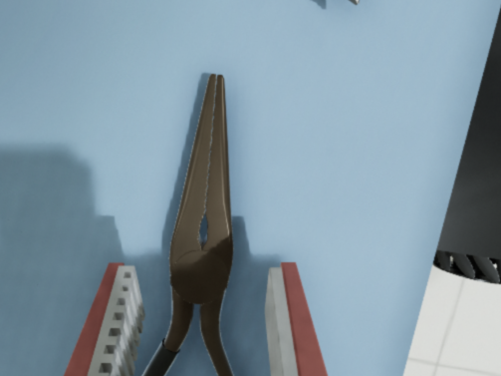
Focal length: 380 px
### how far do I still have to push forward to be even with the brown long nose pliers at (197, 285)
Tell me briefly.
The brown long nose pliers are 1.1cm ahead.

### How far is the surface at (202, 304) beyond where the jaws currently end, along the gripper axis? Tell me briefly.
About 1.0cm along the axis.

### lateral delta fingertips to the brown long nose pliers
Tell me briefly.
About 0.3cm to the left.

